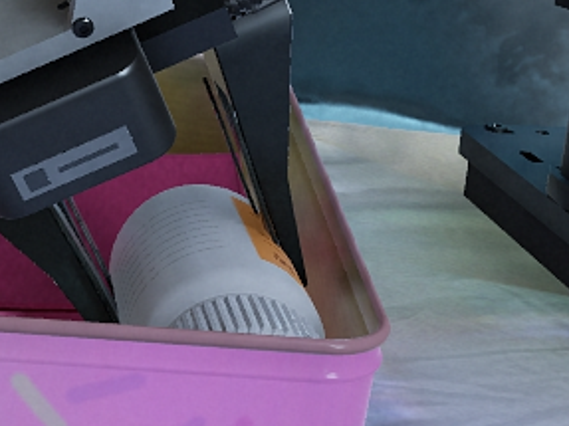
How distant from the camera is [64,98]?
32.0 centimetres

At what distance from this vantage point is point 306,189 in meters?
0.489

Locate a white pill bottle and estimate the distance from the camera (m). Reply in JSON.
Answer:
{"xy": [213, 240], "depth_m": 0.405}

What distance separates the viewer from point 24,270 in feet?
1.546

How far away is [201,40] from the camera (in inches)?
13.23

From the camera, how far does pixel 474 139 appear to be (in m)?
0.658

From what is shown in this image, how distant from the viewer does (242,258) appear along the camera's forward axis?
394 millimetres

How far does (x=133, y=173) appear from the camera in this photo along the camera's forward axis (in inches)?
19.94

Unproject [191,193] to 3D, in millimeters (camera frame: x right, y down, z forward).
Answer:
(-25, -5, 440)

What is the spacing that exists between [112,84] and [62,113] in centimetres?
1.1

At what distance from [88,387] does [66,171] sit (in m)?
0.051

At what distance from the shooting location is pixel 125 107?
1.065ft

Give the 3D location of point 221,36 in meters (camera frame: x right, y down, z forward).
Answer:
(-0.013, -0.036, 0.337)
